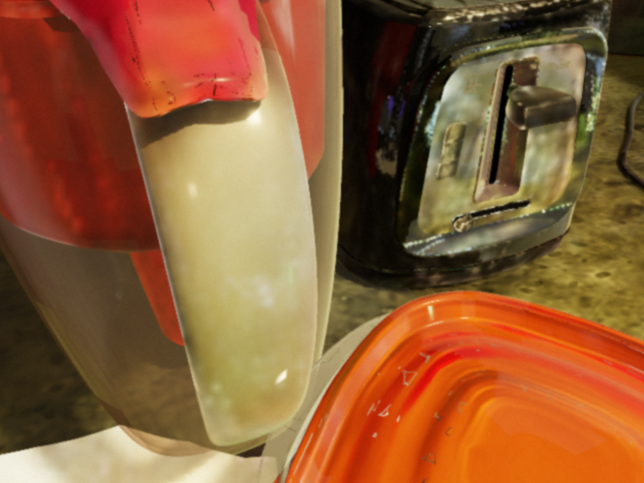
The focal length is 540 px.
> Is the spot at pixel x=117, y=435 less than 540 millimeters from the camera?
Yes
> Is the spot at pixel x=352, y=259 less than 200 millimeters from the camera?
No
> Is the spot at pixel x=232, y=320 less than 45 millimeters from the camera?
No
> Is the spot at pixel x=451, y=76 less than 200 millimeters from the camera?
No
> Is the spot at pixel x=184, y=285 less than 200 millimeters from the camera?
Yes
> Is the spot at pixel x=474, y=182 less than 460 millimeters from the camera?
Yes
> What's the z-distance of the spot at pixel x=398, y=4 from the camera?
301 millimeters
